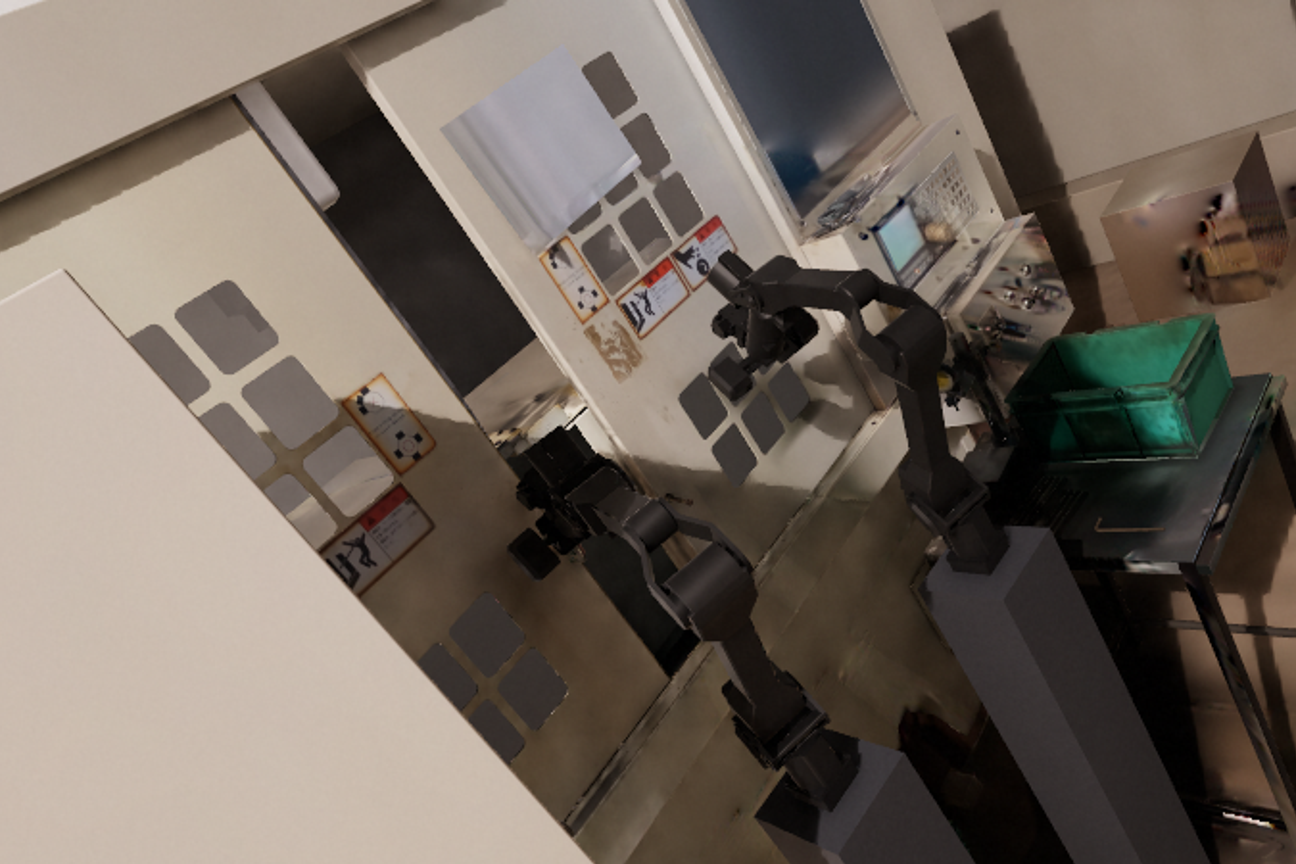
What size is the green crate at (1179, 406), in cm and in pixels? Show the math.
Real span ≈ 35.8 cm
Edge pixels: (1010, 414), (1232, 380)
Span in the image = √((1232 - 1010)² + (414 - 380)²) = 225 px
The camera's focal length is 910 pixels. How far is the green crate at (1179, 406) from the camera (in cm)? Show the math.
Distance from the camera = focal length · real span / span in the image = 910 · 35.8 / 225 = 144.8 cm
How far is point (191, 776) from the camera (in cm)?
53.0
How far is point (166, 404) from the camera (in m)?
0.517
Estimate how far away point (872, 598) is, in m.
1.861
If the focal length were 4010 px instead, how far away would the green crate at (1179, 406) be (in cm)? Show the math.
Distance from the camera = focal length · real span / span in the image = 4010 · 35.8 / 225 = 638.0 cm
